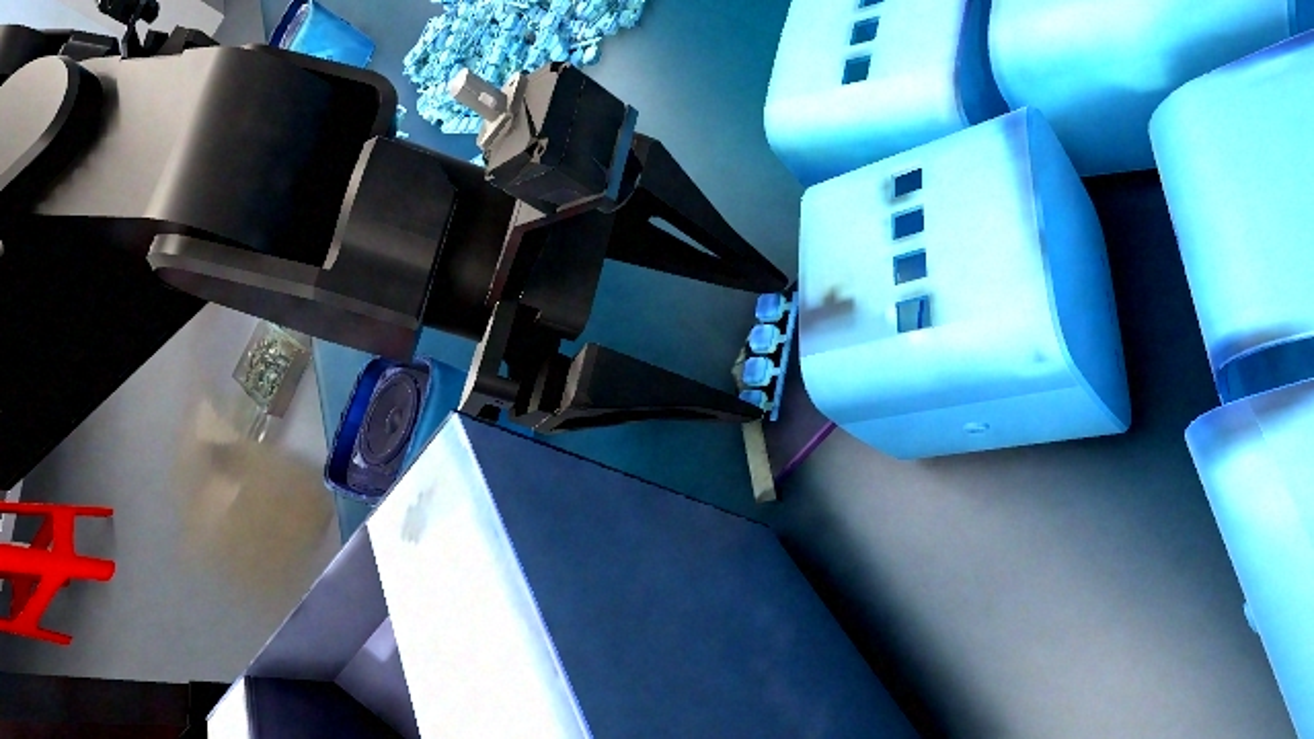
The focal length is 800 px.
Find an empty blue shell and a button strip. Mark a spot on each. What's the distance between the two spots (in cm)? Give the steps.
Empty blue shell: pixel (933, 386), depth ≈ 20.1 cm
Button strip: pixel (773, 335), depth ≈ 30.5 cm
Difference in the image plane ≈ 3.0 cm
Depth difference = 30.5 - 20.1 = 10.4 cm
Total distance = √(difference in the image plane² + depth difference²) = √(3.0² + 10.4²) = 10.8 cm
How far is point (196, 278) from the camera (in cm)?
23.5
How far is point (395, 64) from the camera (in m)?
0.70
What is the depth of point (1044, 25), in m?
0.21
